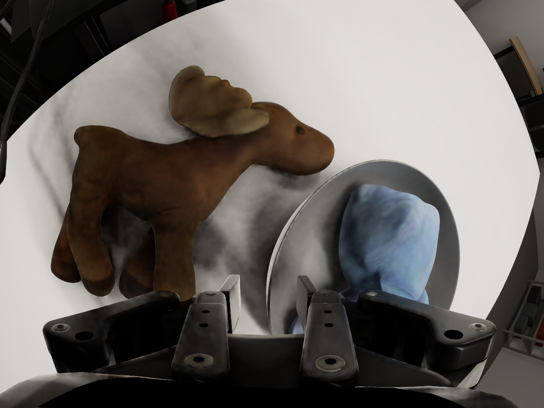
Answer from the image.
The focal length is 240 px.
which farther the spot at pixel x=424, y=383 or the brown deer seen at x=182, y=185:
The brown deer seen at x=182, y=185
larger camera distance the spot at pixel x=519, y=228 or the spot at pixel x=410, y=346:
The spot at pixel x=519, y=228
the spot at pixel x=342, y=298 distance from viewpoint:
4.0 inches
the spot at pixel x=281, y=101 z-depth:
7.8 inches
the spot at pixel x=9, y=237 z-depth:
5.1 inches
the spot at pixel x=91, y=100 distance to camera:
6.2 inches
